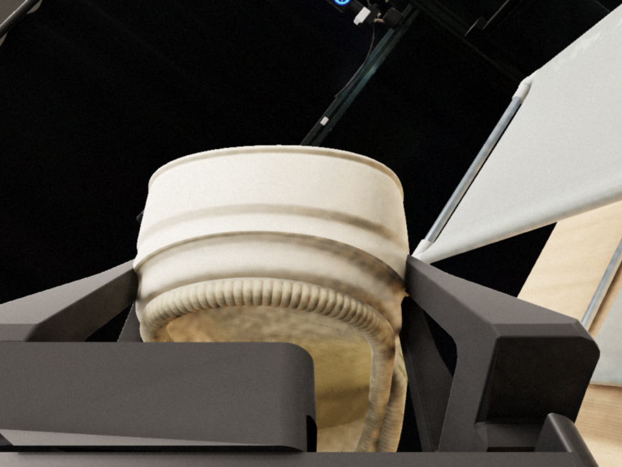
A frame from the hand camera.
What distance separates the spot at x=550, y=117 from the camera? About 447 mm.
Determine the additional camera distance of the spot at x=586, y=439 over the spot at x=236, y=192. About 323 mm.
Along the viewing direction, how far away is the spot at x=365, y=207? About 138 mm.
The spot at x=12, y=61 — depth? About 1524 mm.
Along the viewing direction, how far away is the spot at x=47, y=311? About 101 mm.
How far does the spot at x=403, y=108 lie from the point of view of this shot? About 1762 mm.
Quick check: how far is the spot at x=365, y=207 from the spot at x=550, y=117? About 376 mm.
